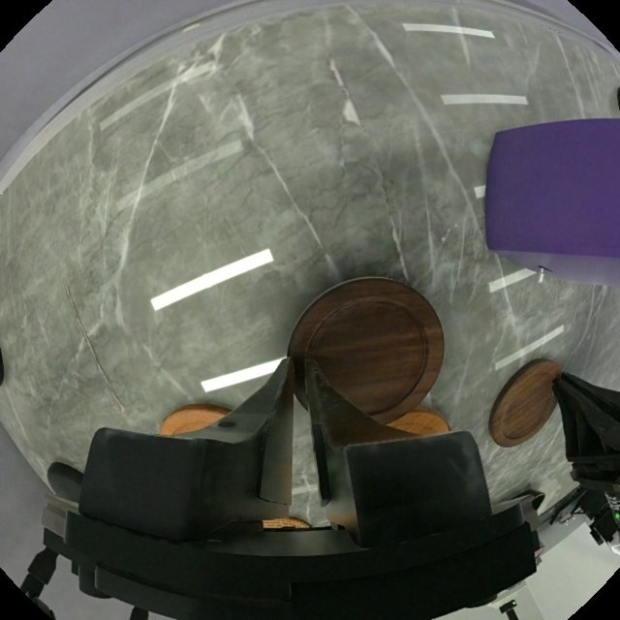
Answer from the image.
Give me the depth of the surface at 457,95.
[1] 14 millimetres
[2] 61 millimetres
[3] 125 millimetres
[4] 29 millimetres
3
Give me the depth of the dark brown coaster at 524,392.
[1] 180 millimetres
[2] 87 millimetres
1
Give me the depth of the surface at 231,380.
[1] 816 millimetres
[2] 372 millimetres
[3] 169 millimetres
3
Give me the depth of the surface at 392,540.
21 millimetres
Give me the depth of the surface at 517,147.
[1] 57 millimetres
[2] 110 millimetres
2
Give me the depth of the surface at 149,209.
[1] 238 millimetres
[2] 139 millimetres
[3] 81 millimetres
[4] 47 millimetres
2
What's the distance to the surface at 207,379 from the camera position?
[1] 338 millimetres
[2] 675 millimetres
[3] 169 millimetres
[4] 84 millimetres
3
